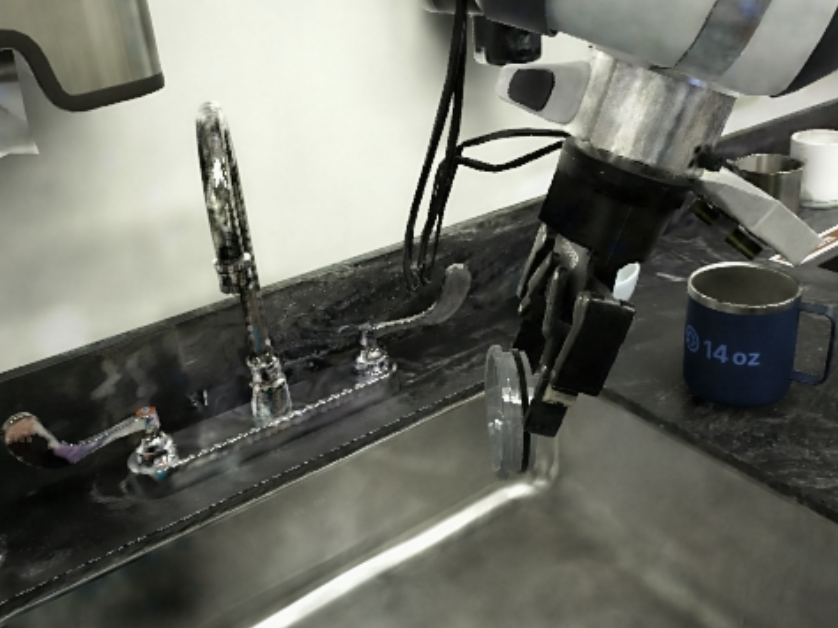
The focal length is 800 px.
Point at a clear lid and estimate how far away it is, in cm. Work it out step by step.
Position in the image: (511, 404)
Opposite edges: (506, 352), (514, 471)
Size in pixels = sqrt((514 - 506)^2 + (471 - 352)^2) = 119 px
Real size: about 7.6 cm
Distance = focal length * real size / size in pixels = 800 * 7.6 / 119 = 51.1 cm
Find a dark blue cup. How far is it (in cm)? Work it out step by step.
Position in the image: (746, 342)
Opposite edges: (756, 408), (764, 265)
Size in pixels = sqrt((764 - 756)^2 + (408 - 265)^2) = 143 px
Real size: about 12.5 cm
Distance = focal length * real size / size in pixels = 800 * 12.5 / 143 = 69.9 cm
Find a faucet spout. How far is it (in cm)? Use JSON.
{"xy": [225, 225], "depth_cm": 48.4}
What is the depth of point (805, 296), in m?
0.860
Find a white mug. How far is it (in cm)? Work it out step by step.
Position in the image: (819, 177)
Opposite edges: (833, 131), (833, 208)
Size in pixels = 208 - 131 = 77 px
Real size: about 11.1 cm
Distance = focal length * real size / size in pixels = 800 * 11.1 / 77 = 115.3 cm
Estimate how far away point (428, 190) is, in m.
0.820
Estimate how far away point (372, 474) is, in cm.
71.5
